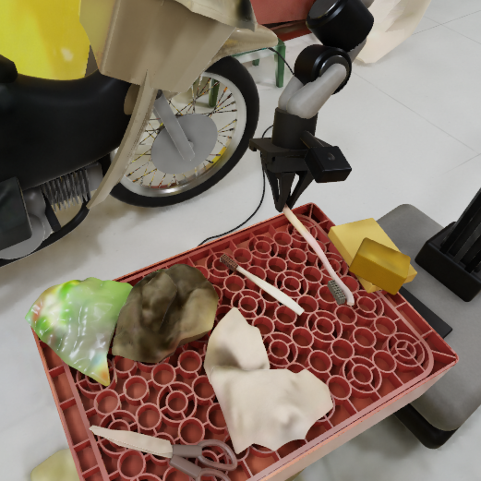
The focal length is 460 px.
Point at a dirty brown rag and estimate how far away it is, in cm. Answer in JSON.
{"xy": [162, 295], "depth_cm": 55.4}
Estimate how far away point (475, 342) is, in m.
1.053
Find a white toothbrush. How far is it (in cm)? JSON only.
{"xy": [226, 260], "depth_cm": 64.5}
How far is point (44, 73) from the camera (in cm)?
186.9
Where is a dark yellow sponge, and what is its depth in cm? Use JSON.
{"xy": [385, 268], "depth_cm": 58.8}
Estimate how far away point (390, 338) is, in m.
0.594
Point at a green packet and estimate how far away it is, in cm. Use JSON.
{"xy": [81, 320], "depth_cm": 55.9}
